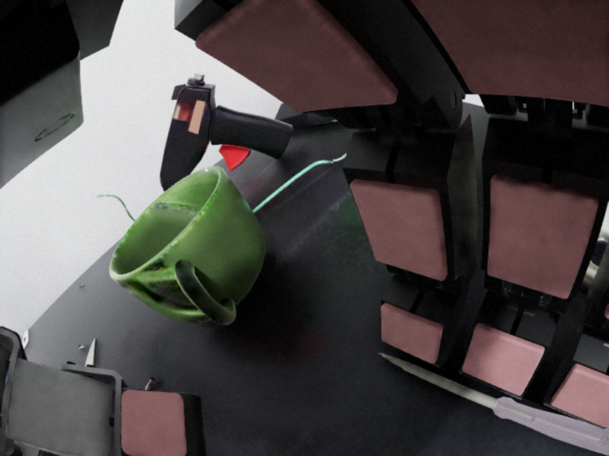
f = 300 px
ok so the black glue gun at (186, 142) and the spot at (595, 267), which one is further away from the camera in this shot The black glue gun at (186, 142) is farther.
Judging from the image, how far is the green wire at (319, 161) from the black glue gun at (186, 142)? 15.1 cm or so.
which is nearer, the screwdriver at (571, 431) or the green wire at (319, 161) The screwdriver sits closer.
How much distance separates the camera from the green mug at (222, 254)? Depth: 14.6 cm.
